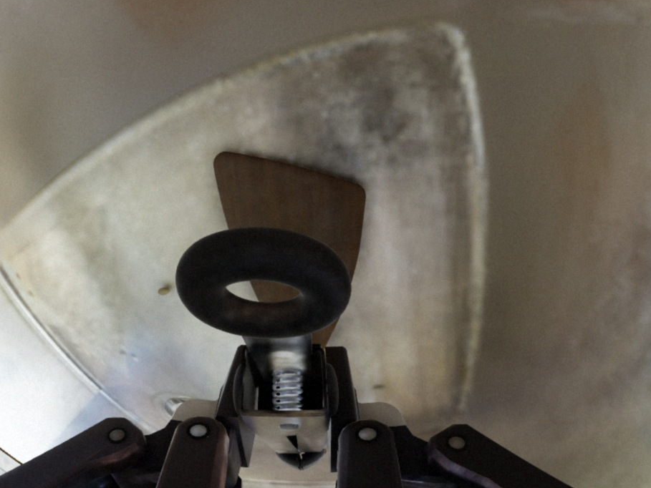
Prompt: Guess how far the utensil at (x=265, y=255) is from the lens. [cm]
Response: ~3.0 cm

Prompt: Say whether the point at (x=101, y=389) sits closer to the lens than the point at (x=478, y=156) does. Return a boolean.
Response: False

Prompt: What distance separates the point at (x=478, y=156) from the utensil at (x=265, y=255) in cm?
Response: ~12.4 cm

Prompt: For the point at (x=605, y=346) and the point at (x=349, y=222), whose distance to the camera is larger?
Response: The point at (x=349, y=222)

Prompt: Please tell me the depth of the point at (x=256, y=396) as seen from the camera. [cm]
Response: ~8.4 cm

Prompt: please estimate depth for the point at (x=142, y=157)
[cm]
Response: ~12.4 cm

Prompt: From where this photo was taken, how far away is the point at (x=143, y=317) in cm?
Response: ~18.5 cm

